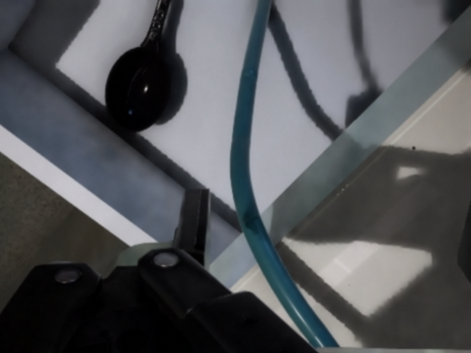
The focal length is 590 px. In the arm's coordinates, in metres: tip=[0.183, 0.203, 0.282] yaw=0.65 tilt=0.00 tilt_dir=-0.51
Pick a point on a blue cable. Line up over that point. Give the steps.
Blue cable: at (314, 330)
Where the gripper would land: (278, 61)
Error right in the image ≈ 0.003 m
Error up in the image ≈ -0.056 m
Image right, in the arm's axes = (cos(yaw), sin(yaw)) = (cos(0.65), sin(0.65)) = (0.796, 0.605)
Image up, in the arm's axes = (-sin(yaw), cos(yaw)) = (-0.605, 0.796)
Move = error right × image right + error up × image up = 0.003 × (0.796, 0.605) + (-0.056) × (-0.605, 0.796) = (0.036, -0.043) m
New position = tip + move = (0.183, 0.203) + (0.036, -0.043) = (0.219, 0.160) m
Distance to move = √(0.036² + (-0.043)²) = 0.056 m
Lined up before the move (within 0.02 m)? 0.056 ≥ 0.02, so no
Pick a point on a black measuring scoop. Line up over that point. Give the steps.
Black measuring scoop: at (128, 107)
Where the gripper would land: (278, 61)
Error right in the image ≈ -0.092 m
Error up in the image ≈ -0.028 m
Image right, in the arm's axes = (cos(yaw), sin(yaw)) = (cos(0.65), sin(0.65)) = (0.796, 0.605)
Image up, in the arm's axes = (-sin(yaw), cos(yaw)) = (-0.605, 0.796)
Move = error right × image right + error up × image up = -0.092 × (0.796, 0.605) + (-0.028) × (-0.605, 0.796) = (-0.056, -0.078) m
New position = tip + move = (0.183, 0.203) + (-0.056, -0.078) = (0.127, 0.125) m
Distance to move = √((-0.056)² + (-0.078)²) = 0.096 m
Lined up before the move (within 0.02 m)? 0.096 ≥ 0.02, so no
